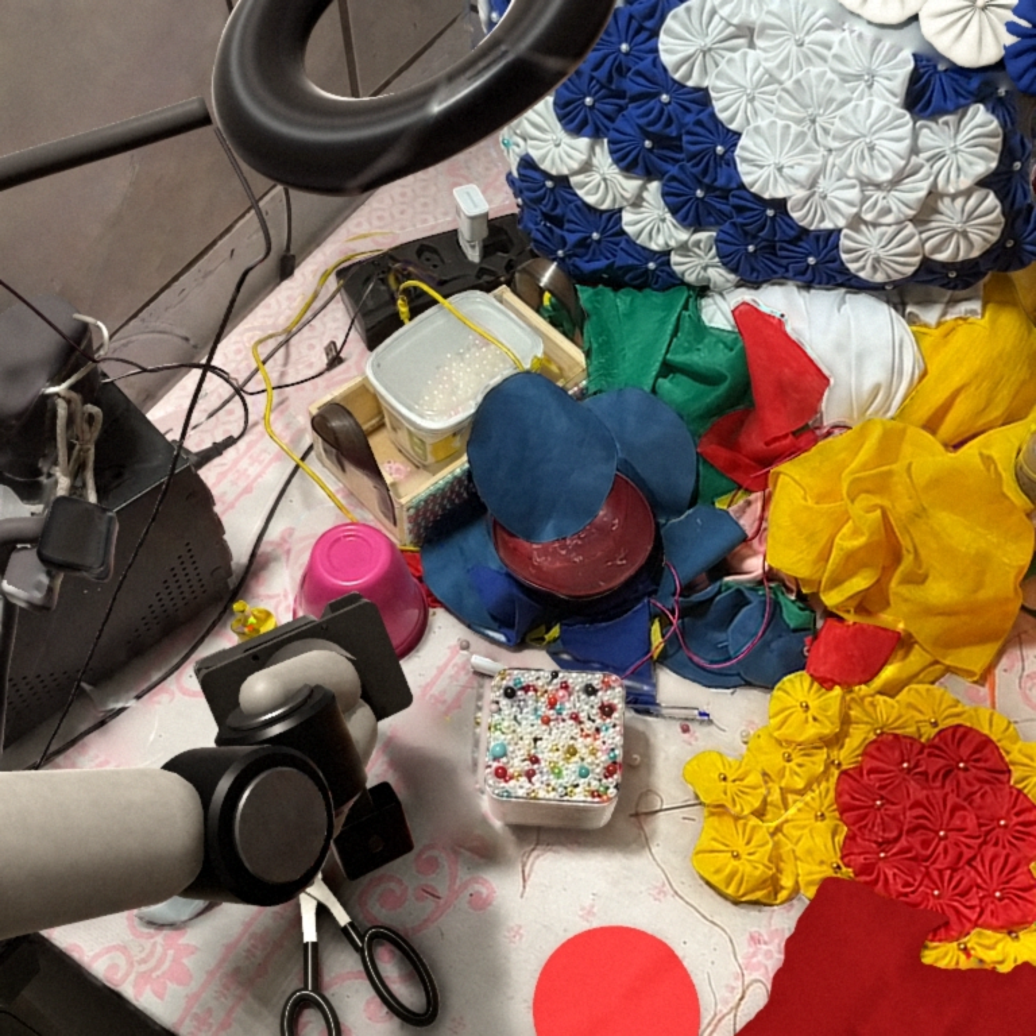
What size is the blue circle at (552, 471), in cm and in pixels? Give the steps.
True span ≈ 11.3 cm
Opposite edges: (475, 413), (601, 508)
Apparent span = √((601 − 475)² + (508 − 413)²) = 158 px
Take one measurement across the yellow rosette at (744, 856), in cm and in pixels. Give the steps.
True span ≈ 4.9 cm
Opposite edges: (696, 843), (772, 864)
Apparent span = √((772 − 696)² + (864 − 843)²) = 79 px
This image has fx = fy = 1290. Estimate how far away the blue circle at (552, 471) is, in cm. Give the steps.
Depth = focal length × true span ÷ apparent span = 1290 × 11.3 ÷ 158 = 92.3 cm
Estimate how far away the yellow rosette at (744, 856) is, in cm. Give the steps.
Depth = focal length × true span ÷ apparent span = 1290 × 4.9 ÷ 79 = 80.0 cm
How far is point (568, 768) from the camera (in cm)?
80.9
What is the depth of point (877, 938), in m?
0.777
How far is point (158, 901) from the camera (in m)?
0.497
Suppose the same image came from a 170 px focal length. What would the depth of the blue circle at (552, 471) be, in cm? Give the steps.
Depth = focal length × true span ÷ apparent span = 170 × 11.3 ÷ 158 = 12.2 cm
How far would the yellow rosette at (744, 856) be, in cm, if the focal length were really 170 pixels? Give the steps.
Depth = focal length × true span ÷ apparent span = 170 × 4.9 ÷ 79 = 10.5 cm
